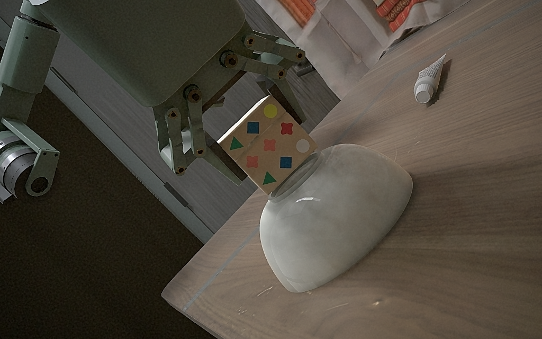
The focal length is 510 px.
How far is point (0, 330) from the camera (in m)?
1.76
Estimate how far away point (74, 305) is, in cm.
185.0
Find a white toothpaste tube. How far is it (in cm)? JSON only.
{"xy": [433, 80], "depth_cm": 53.9}
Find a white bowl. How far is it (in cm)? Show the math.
Pixel: (355, 188)
Endpoints: (272, 269), (387, 156)
Apparent span = √((387 - 272)² + (269 - 156)²) = 161 px
True span ≈ 12.8 cm
Depth = focal length · true span / apparent span = 510 · 12.8 / 161 = 40.5 cm
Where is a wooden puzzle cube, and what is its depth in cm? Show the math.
Pixel: (253, 140)
Endpoints: (242, 117), (293, 171)
Apparent span = √((293 - 242)² + (171 - 117)²) = 74 px
True span ≈ 5.8 cm
Depth = focal length · true span / apparent span = 510 · 5.8 / 74 = 40.0 cm
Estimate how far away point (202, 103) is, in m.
0.36
